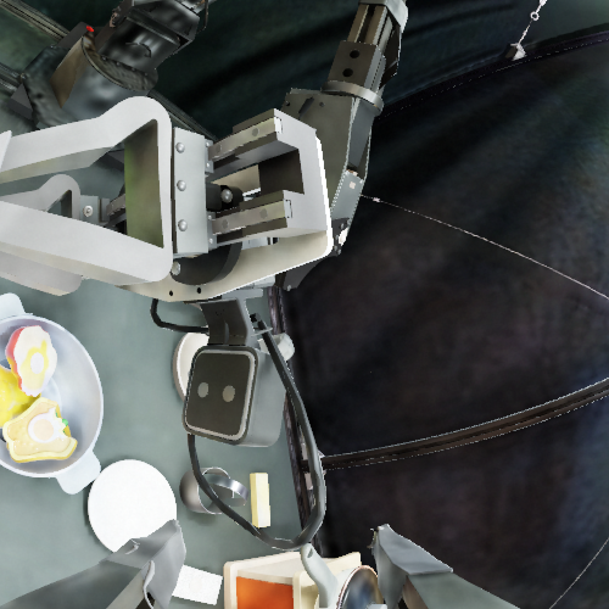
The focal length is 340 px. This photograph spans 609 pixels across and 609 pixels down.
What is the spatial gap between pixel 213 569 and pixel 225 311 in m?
0.34

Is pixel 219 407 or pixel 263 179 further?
pixel 219 407

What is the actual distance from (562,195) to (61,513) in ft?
2.37

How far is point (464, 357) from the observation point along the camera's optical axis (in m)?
0.43

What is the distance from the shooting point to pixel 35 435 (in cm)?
18.2

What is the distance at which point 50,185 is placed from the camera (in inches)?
4.37

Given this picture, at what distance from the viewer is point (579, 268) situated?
0.36m

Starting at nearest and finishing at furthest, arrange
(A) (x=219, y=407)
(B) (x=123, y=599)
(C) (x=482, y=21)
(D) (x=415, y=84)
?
(B) (x=123, y=599), (A) (x=219, y=407), (C) (x=482, y=21), (D) (x=415, y=84)

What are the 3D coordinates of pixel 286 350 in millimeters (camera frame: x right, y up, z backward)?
(-19, -51, -370)

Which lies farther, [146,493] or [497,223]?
[497,223]

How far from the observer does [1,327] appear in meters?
0.18

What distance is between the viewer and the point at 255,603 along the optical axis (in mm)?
272

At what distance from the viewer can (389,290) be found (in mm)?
517

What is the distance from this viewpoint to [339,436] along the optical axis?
19.48 inches

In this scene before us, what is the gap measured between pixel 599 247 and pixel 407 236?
12.30 inches

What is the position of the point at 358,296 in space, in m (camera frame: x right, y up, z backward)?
(0.088, 0.013, -0.543)

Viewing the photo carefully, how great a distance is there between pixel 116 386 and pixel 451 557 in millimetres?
484
